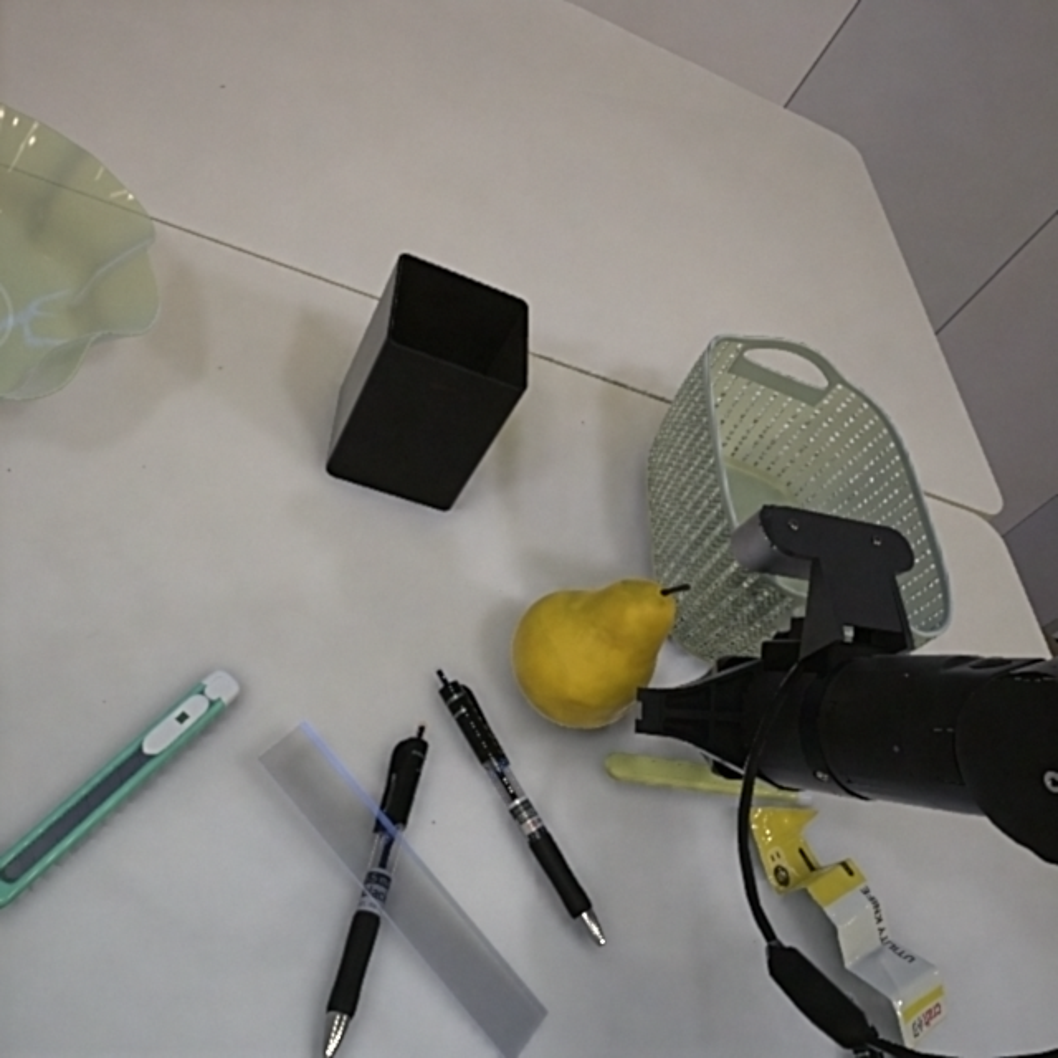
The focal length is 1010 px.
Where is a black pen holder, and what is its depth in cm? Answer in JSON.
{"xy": [420, 369], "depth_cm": 48.9}
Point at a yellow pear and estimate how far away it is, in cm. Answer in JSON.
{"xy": [574, 655], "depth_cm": 47.8}
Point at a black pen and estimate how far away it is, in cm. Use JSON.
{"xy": [549, 857], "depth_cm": 45.5}
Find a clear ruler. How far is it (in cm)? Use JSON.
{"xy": [336, 824], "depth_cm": 41.4}
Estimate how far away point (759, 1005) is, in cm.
47.0
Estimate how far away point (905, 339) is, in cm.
96.7
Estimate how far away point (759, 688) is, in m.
0.433
